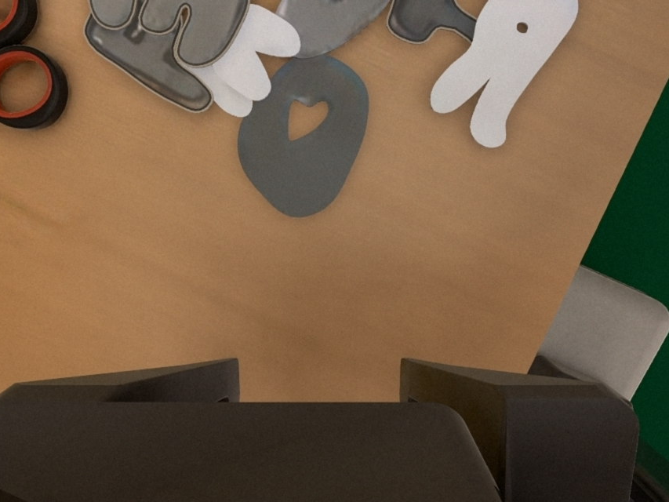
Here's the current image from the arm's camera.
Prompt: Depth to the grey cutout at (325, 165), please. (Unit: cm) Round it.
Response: 20 cm.

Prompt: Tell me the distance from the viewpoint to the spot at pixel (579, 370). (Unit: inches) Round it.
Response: 30 in.

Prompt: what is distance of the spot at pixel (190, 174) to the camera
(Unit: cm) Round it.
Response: 20 cm.

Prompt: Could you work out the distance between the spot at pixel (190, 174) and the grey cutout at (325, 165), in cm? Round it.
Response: 6 cm.

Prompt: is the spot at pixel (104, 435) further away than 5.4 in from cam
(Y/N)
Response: N.

